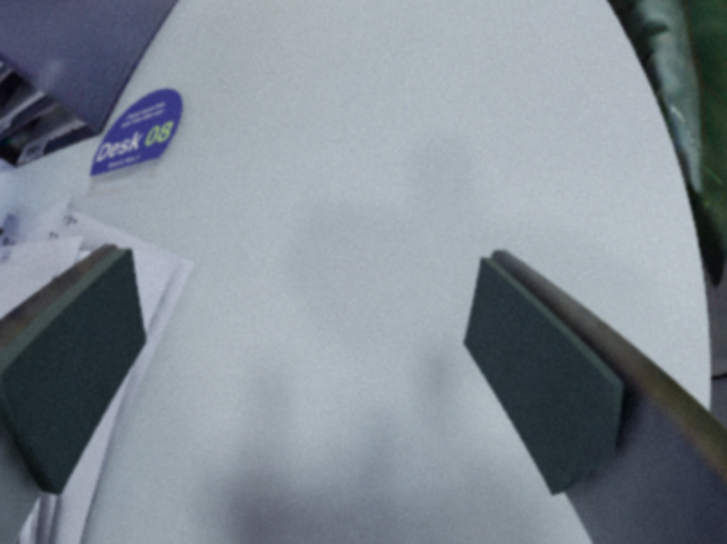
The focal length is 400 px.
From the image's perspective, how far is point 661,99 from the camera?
0.723 feet

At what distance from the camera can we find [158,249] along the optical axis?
24.8cm

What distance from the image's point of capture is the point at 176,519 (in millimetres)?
177

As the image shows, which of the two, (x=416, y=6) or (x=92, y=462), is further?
(x=416, y=6)

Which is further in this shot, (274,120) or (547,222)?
(274,120)

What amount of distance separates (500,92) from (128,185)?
290mm

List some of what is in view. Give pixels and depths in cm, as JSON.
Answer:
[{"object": "rounded blue table sign", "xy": [162, 122], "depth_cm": 30.0}]

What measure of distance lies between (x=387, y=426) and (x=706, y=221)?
0.723 ft

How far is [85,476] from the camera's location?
19.9 centimetres

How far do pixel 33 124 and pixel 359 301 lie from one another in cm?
61.4

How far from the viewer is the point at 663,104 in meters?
0.220

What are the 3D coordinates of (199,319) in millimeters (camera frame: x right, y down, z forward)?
(-94, 28, 218)

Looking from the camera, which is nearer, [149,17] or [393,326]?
[393,326]

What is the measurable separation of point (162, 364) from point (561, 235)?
0.751ft

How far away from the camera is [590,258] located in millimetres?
165

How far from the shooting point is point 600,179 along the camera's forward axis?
0.174 metres

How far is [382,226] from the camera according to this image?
0.202m

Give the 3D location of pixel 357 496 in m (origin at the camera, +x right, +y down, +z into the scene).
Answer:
(0.000, 0.099, 0.160)
